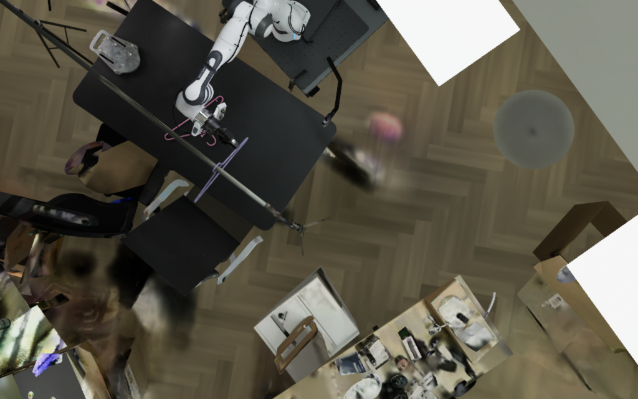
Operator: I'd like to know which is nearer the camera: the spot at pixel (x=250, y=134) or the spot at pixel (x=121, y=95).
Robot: spot at pixel (x=121, y=95)
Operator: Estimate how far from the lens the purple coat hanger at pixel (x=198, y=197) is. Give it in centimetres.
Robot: 317
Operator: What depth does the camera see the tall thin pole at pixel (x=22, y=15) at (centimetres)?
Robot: 308
